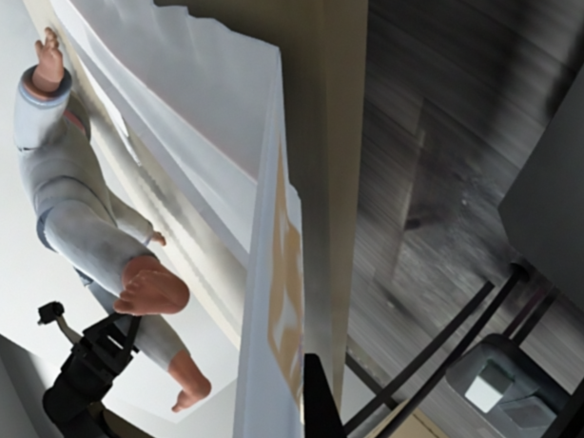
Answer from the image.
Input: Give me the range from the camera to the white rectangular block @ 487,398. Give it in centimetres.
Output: 84.6cm
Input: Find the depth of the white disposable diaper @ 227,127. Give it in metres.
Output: 0.087m
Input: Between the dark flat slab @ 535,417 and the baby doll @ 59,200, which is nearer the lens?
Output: The baby doll
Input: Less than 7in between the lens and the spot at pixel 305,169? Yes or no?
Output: Yes
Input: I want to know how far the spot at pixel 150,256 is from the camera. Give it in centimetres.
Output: 36.7cm
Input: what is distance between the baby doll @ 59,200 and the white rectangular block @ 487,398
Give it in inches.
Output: 33.8in
